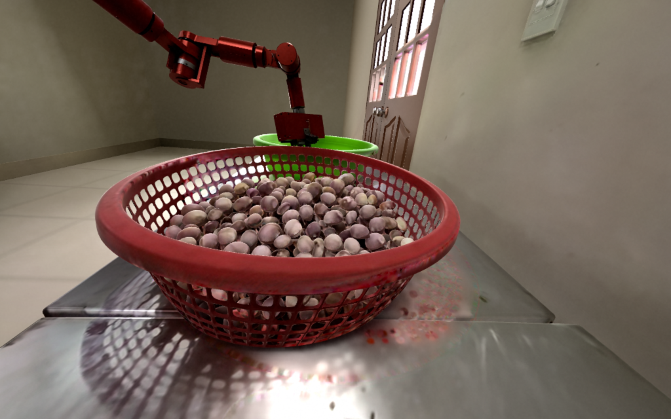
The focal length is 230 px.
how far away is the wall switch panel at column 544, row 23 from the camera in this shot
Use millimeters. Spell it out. four hundred millimetres
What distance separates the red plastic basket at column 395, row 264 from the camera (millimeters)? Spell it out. one hundred forty-eight millimetres
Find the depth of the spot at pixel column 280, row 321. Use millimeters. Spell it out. one hundred seventy-four millimetres
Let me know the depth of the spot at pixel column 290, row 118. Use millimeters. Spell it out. six hundred forty-two millimetres
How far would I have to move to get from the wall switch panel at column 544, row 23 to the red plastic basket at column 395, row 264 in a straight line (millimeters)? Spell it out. five hundred fifty millimetres
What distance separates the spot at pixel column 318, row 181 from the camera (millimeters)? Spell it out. four hundred millimetres
